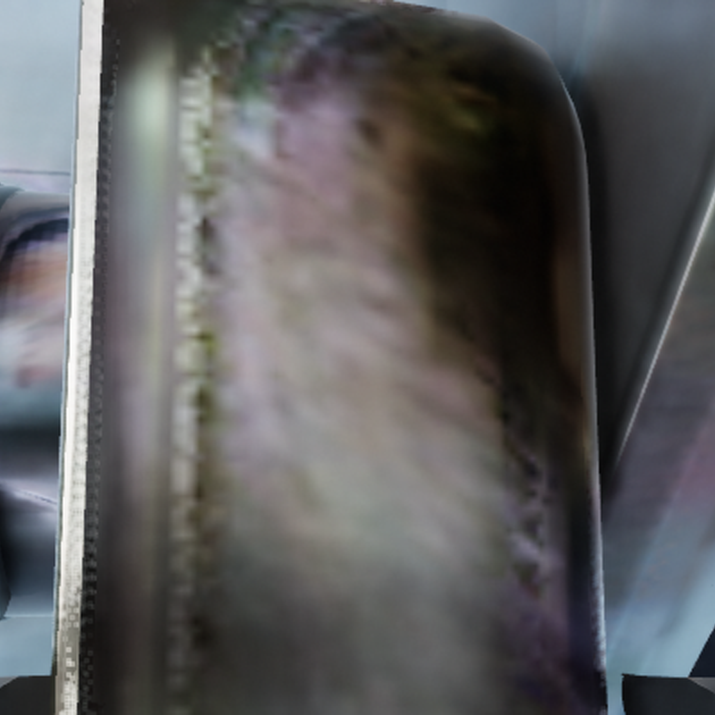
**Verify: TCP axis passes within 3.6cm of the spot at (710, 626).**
no

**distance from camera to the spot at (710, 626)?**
19.2cm

